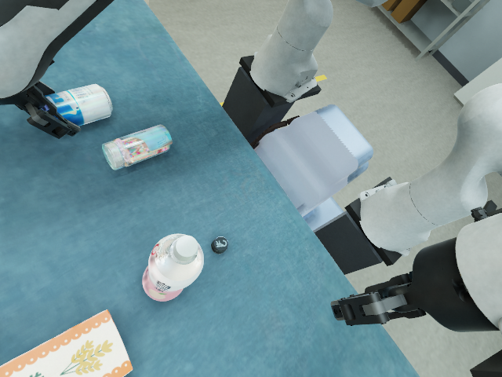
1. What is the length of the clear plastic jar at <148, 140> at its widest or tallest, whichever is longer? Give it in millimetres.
98 mm
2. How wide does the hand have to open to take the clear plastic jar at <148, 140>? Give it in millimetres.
52 mm
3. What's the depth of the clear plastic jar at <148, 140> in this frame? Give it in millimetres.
549 mm
